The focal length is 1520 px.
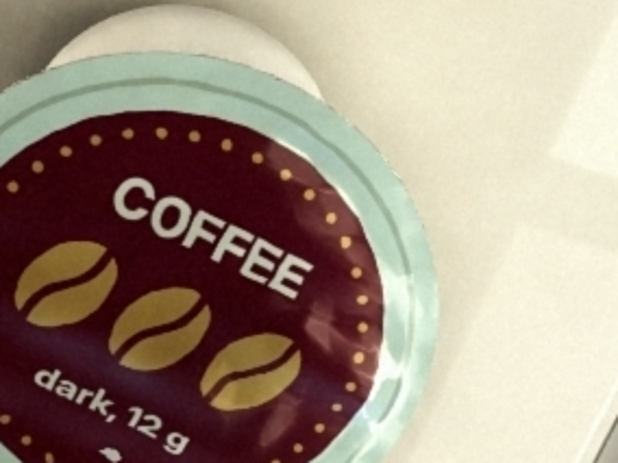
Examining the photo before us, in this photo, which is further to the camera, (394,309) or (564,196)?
(564,196)

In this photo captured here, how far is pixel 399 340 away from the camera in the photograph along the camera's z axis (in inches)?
5.55

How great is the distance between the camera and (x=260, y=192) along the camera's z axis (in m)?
0.134

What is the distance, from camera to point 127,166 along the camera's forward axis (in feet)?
0.435

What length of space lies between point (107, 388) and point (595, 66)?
0.238 feet

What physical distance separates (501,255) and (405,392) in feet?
0.160

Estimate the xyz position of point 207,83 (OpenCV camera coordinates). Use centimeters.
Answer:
(-0.9, -1.3, 13.0)

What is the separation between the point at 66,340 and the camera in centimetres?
13.9

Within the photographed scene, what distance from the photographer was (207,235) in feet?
0.444

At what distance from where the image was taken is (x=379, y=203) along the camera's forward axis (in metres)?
0.136

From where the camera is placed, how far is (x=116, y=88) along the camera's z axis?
0.130 m

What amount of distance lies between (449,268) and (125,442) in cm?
5.8

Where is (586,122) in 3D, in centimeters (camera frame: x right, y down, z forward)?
(3.3, -1.3, 18.2)

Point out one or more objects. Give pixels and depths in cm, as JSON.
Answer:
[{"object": "coffee pod", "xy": [127, 357], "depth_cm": 13.9}]

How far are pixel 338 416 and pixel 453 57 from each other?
0.053 metres

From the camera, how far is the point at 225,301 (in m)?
0.138
